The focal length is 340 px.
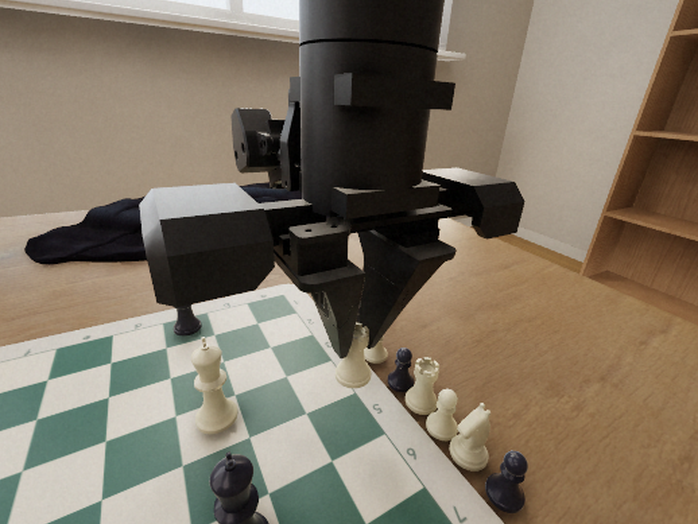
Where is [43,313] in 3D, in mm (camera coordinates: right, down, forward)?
(-290, 48, 332)

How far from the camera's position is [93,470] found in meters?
0.197

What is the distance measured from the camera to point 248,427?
225mm

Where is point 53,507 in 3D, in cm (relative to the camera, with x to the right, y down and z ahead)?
(-15.1, 12.5, 17.9)

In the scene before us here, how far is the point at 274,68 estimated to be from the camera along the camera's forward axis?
5.688 ft

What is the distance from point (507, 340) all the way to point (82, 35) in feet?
6.144

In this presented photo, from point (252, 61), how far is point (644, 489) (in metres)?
1.962

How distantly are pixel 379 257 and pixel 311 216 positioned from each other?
0.053 metres

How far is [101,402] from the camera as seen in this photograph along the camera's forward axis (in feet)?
0.784

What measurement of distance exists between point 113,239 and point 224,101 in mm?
1474

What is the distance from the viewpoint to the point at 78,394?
244 mm

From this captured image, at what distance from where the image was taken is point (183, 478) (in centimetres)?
19.4

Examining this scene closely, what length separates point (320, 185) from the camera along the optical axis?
0.144m

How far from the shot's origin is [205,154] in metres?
1.748

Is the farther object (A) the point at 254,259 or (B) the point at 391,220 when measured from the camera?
(B) the point at 391,220

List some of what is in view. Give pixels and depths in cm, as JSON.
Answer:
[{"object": "white chessman", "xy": [355, 371], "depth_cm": 20.7}, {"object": "white chess king", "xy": [210, 379], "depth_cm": 20.7}, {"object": "dark cloth", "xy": [112, 224], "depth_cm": 50.4}]

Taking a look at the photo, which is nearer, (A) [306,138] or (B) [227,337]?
(A) [306,138]

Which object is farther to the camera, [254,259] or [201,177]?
[201,177]
